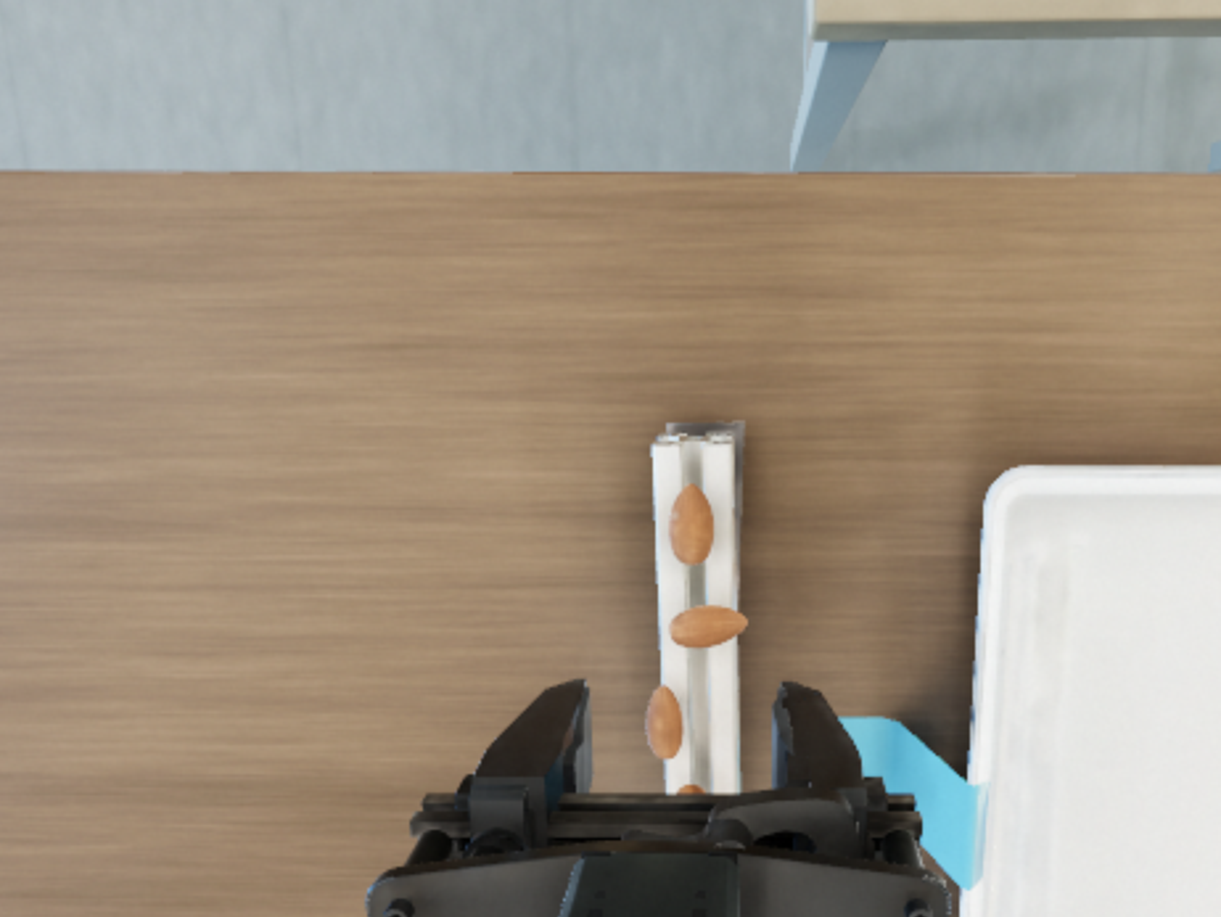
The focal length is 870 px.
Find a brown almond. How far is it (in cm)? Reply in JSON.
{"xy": [691, 508], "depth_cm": 21.1}
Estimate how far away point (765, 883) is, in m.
0.15
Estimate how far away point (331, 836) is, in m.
0.26
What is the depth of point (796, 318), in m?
0.23
